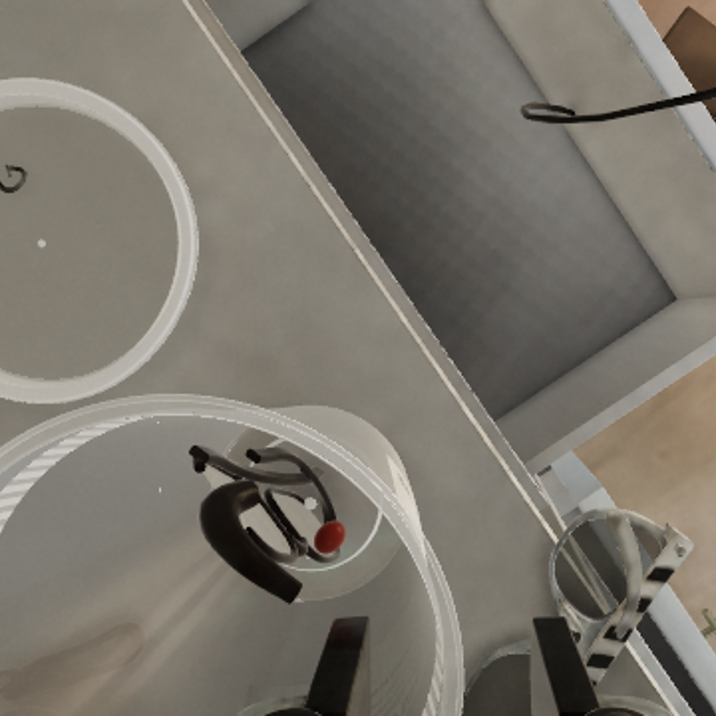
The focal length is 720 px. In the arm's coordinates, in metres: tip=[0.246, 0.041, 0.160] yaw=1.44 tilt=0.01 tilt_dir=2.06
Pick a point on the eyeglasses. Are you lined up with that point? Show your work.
Eyeglasses: at (637, 559)
Where the gripper would land: (447, 488)
Offset right in the image ≈ 0.068 m
Offset up in the image ≈ -0.020 m
Image right, in the arm's axes = (cos(yaw), sin(yaw)) = (cos(1.44), sin(1.44)) = (0.130, 0.991)
Image up, in the arm's axes = (-sin(yaw), cos(yaw)) = (-0.991, 0.130)
Move = offset right × image right + offset up × image up = 0.068 × (0.130, 0.991) + (-0.020) × (-0.991, 0.130) = (0.029, 0.065) m
New position = tip + move = (0.246, 0.041) + (0.029, 0.065) = (0.275, 0.106) m
Length of the move = √(0.029² + 0.065²) = 0.071 m
Lined up (within 0.02 m)? 0.071 ≥ 0.02, so no
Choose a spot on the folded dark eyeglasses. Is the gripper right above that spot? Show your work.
Folded dark eyeglasses: at (275, 524)
Where the gripper would land: (447, 488)
Offset right in the image ≈ -0.050 m
Offset up in the image ≈ 0.007 m (measured parallel to the ground, though from here the point appears below the landing spot)
Image right, in the arm's axes = (cos(yaw), sin(yaw)) = (cos(1.44), sin(1.44)) = (0.130, 0.991)
Image up, in the arm's axes = (-sin(yaw), cos(yaw)) = (-0.991, 0.130)
Move = offset right × image right + offset up × image up = -0.050 × (0.130, 0.991) + 0.007 × (-0.991, 0.130) = (-0.013, -0.049) m
New position = tip + move = (0.246, 0.041) + (-0.013, -0.049) = (0.233, -0.008) m
Length of the move = √((-0.013)² + (-0.049)²) = 0.051 m
Lined up (within 0.02 m)? 0.051 ≥ 0.02, so no
